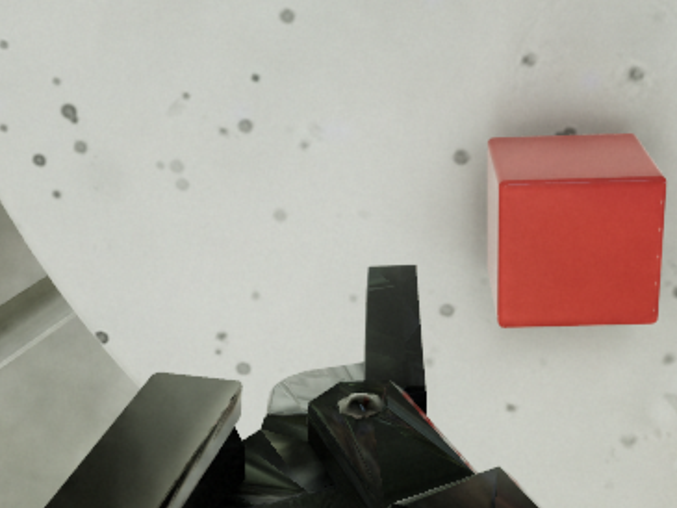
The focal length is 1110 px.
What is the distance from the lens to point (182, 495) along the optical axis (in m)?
0.104

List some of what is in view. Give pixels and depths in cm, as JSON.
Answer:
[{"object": "red block", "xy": [562, 254], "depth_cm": 20.1}]

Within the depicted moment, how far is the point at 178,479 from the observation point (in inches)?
4.06

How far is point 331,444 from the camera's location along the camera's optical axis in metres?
0.114

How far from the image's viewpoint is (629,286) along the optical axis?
0.202 meters

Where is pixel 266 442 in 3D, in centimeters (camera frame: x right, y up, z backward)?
(-0.8, -2.1, -12.5)

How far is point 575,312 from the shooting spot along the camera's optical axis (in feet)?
0.672

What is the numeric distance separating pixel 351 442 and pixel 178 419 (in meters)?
0.018

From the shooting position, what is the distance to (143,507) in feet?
0.325

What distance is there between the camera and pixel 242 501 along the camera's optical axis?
11.5 cm

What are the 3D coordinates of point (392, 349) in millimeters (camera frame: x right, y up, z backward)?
(7, -12, -138)

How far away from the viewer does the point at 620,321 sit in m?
0.205
